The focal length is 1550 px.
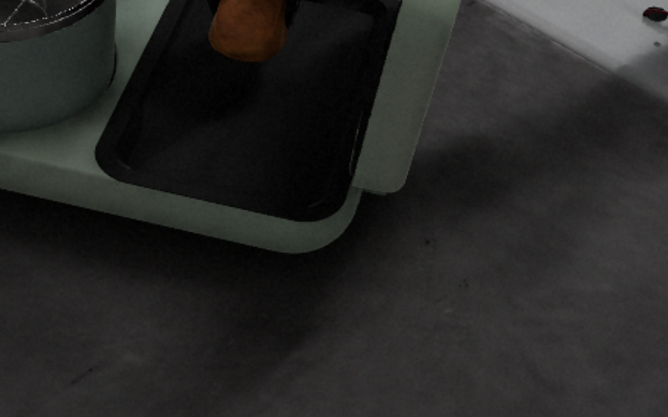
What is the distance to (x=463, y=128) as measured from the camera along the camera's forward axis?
45.56 inches

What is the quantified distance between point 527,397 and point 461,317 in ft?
0.243

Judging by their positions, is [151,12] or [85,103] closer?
[85,103]

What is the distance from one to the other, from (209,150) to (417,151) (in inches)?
6.75

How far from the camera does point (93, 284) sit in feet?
3.330

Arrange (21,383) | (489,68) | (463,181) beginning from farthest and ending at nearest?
(489,68), (463,181), (21,383)

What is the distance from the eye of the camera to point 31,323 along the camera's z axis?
3.237ft

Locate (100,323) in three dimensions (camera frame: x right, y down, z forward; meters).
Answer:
(-0.150, 0.074, 0.992)

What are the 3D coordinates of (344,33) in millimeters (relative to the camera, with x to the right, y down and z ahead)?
(8, -130, 1146)

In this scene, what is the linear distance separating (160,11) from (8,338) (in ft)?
0.940

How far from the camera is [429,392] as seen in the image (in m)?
0.977

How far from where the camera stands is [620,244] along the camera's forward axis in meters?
1.086

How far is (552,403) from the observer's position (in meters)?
0.980

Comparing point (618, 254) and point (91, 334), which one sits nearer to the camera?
point (91, 334)

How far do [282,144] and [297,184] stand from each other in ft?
0.129

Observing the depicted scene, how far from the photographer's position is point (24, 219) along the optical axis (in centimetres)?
105.0

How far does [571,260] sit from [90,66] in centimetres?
35.4

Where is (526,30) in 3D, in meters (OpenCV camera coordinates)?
(0.155, -0.144, 1.249)

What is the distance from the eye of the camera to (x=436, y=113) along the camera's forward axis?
1166 mm

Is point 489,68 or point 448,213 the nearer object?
point 448,213

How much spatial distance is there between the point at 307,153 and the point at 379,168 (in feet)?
0.379

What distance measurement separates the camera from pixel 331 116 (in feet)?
3.541

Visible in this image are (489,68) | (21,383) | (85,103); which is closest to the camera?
(21,383)
